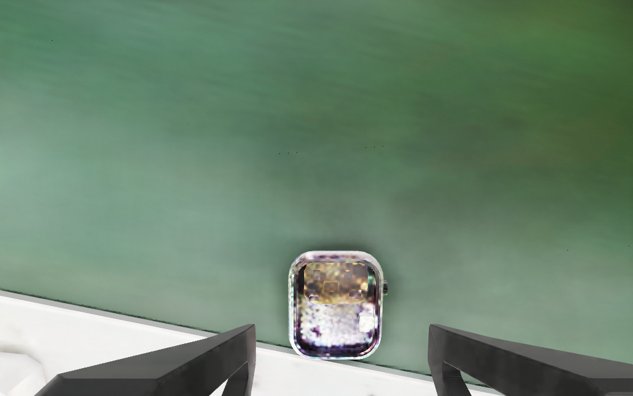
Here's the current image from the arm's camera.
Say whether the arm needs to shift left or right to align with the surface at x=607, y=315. Right.
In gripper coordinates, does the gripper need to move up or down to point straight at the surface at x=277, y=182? Up.
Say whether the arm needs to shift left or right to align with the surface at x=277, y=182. Left.
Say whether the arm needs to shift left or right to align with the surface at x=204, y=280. Left.
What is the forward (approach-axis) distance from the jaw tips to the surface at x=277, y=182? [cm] About 3.3 cm.
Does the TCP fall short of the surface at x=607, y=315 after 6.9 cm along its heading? No.
